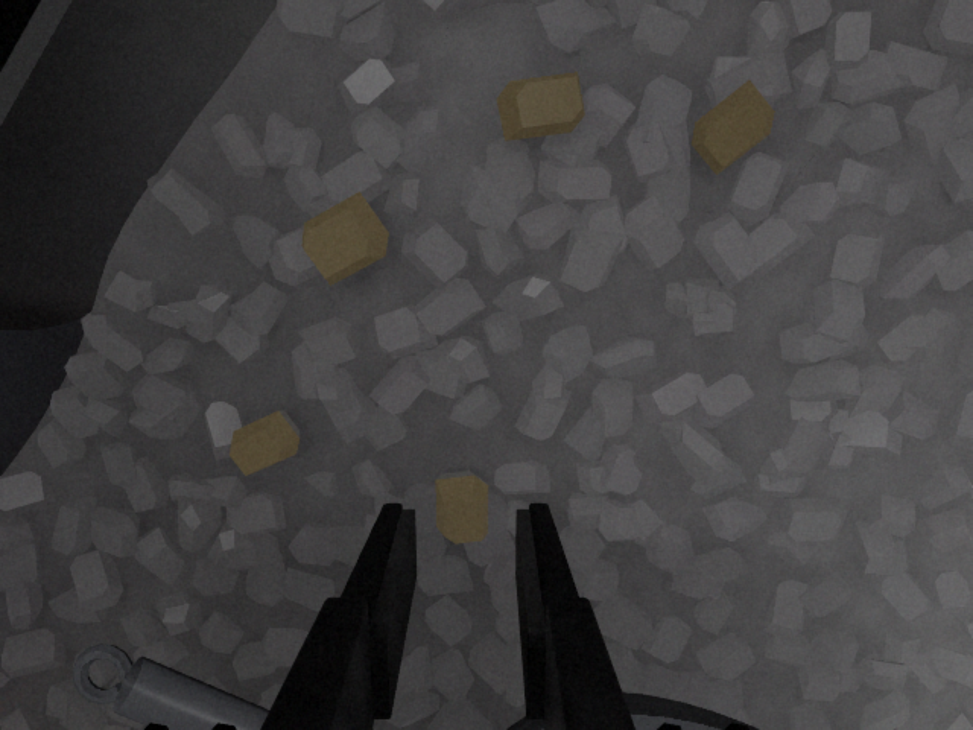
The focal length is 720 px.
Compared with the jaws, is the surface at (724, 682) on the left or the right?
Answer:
right
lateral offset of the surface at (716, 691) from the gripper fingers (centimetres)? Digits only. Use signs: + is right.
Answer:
6.6
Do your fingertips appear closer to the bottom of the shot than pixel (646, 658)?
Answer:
no
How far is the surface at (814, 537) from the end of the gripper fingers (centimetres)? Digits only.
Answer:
8.7
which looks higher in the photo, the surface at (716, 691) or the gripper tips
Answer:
the gripper tips
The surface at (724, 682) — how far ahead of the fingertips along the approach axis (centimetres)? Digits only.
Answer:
1.6
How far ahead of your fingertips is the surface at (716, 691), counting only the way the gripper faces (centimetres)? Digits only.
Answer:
1.3
